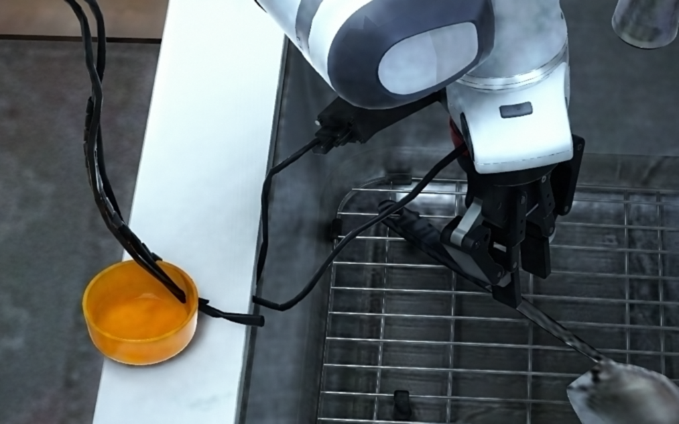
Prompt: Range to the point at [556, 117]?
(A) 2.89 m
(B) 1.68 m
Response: (B)

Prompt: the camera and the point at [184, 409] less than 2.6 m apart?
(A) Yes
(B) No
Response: (A)

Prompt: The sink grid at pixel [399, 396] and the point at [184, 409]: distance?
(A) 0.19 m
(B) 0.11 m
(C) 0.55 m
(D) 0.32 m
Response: (D)

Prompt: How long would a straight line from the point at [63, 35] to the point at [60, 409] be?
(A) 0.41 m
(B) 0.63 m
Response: (B)

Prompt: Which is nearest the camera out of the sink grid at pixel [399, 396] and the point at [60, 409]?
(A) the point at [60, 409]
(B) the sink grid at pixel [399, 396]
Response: (B)

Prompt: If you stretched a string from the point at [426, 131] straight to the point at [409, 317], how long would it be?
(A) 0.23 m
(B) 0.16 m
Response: (B)

